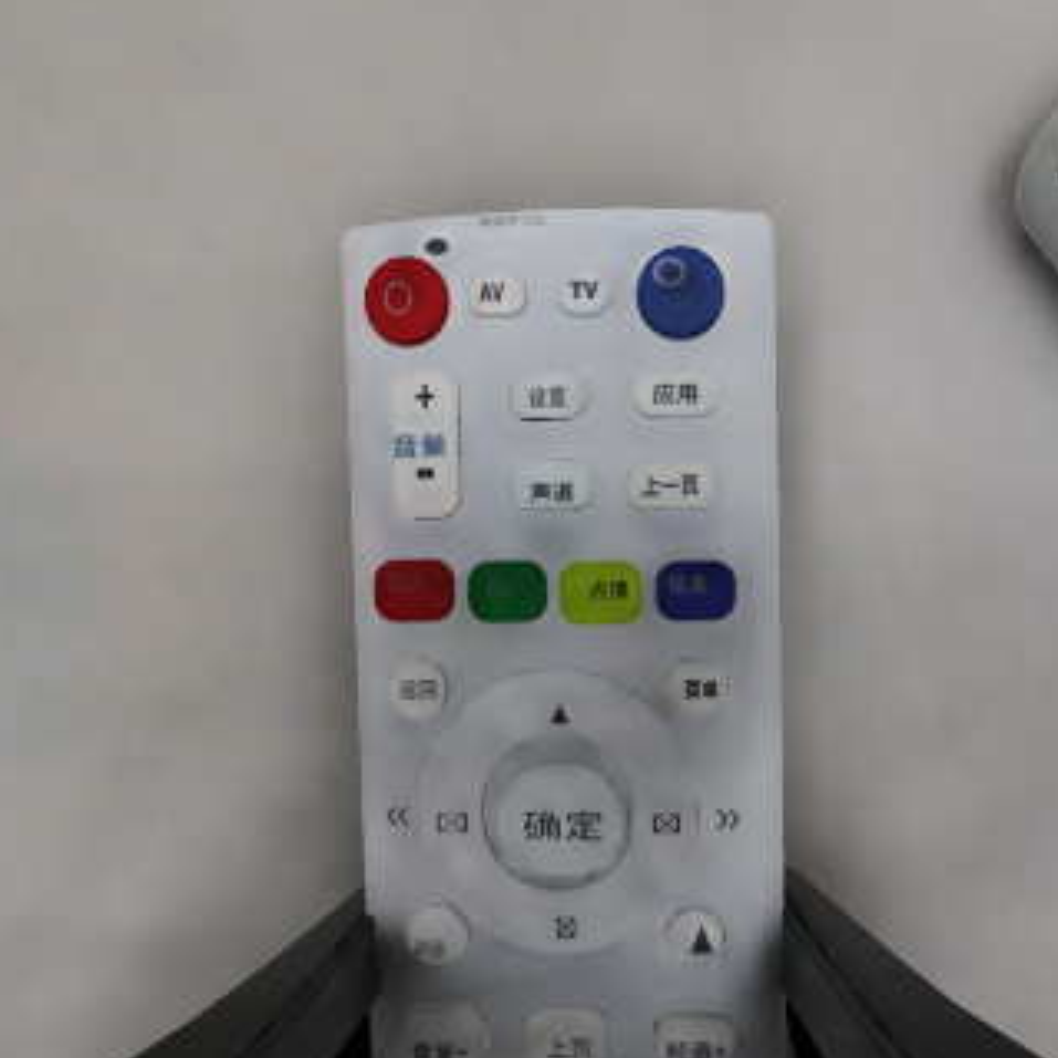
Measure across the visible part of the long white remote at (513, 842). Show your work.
Real size ~ 4.7 cm
Edge pixels: (365, 845), (782, 838)
Apparent size = sqrt((782 - 365)**2 + (845 - 838)**2) = 417 px
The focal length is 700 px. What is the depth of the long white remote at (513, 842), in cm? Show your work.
Distance = focal length * real size / apparent size = 700 * 4.7 / 417 = 7.9 cm
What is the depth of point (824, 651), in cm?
10.1
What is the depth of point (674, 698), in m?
0.08
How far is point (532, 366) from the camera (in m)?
0.08
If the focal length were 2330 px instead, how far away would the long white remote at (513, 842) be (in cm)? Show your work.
Distance = focal length * real size / apparent size = 2330 * 4.7 / 417 = 26.3 cm
